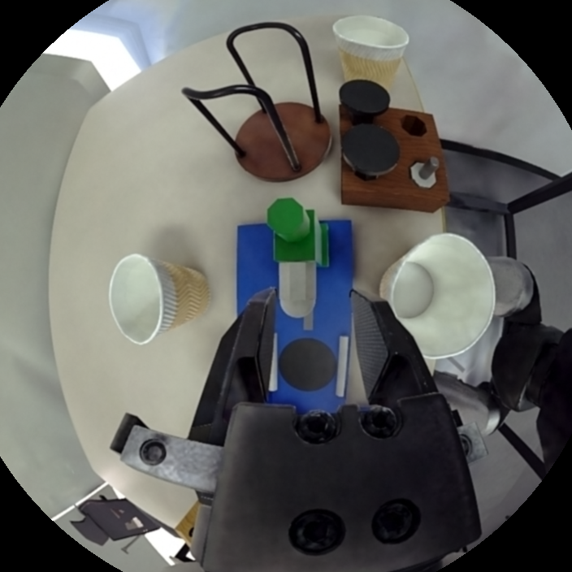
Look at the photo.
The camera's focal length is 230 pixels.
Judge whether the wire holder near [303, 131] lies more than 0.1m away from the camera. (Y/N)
Y
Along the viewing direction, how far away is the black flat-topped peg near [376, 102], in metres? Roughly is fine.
0.12m
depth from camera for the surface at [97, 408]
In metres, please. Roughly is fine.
0.31m
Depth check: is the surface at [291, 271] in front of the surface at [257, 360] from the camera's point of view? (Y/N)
N
